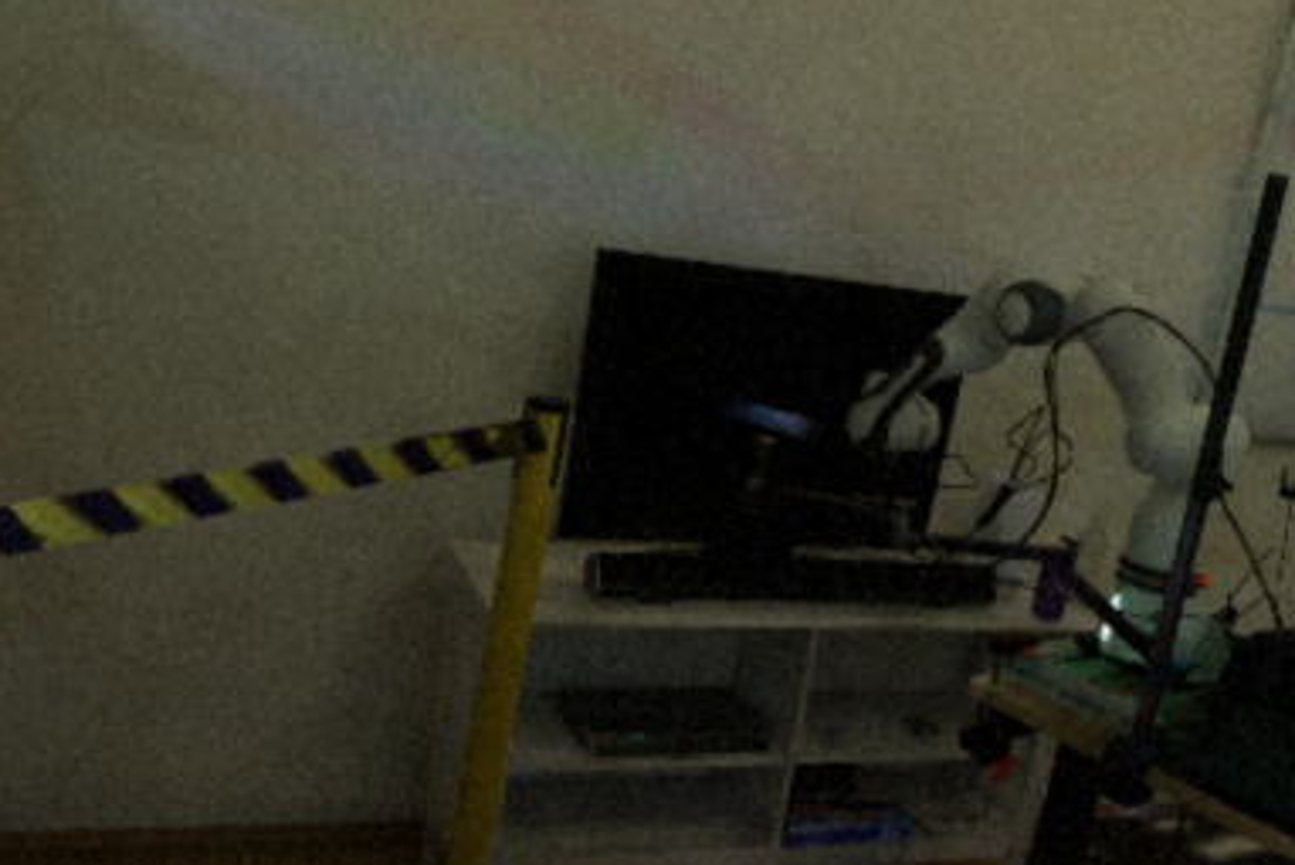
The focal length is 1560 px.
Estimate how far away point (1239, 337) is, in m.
1.98
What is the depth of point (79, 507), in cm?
160.1
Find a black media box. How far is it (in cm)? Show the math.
Location: (666, 707)
Edge pixels: (562, 720), (765, 720)
Size in pixels = 765 - 562 = 203 px
True size: about 37.7 cm
Depth = focal length * true size / size in pixels = 1560 * 37.7 / 203 = 289.7 cm
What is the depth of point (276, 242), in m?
2.61
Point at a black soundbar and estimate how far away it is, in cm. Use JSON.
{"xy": [893, 574], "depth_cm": 290.8}
